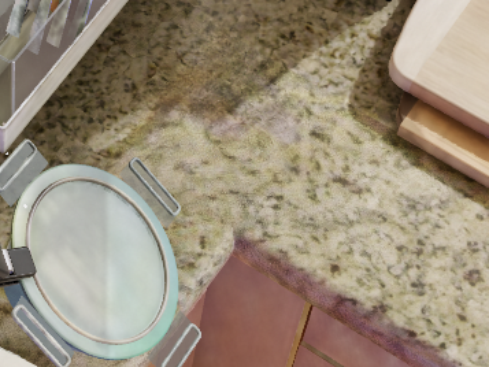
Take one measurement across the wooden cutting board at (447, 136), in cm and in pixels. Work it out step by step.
True span ≈ 3.6 cm
Endpoints: (435, 157), (457, 120)
Span in pixels = √((457 − 435)² + (157 − 120)²) = 43 px
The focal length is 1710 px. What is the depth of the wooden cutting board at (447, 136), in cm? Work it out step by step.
Distance from the camera = focal length × true span / span in pixels = 1710 × 3.6 / 43 = 143.2 cm
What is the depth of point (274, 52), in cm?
147.4
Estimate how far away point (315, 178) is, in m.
1.413
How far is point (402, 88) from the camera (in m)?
1.438
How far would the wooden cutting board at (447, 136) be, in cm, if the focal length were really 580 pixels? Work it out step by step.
Distance from the camera = focal length × true span / span in pixels = 580 × 3.6 / 43 = 48.6 cm
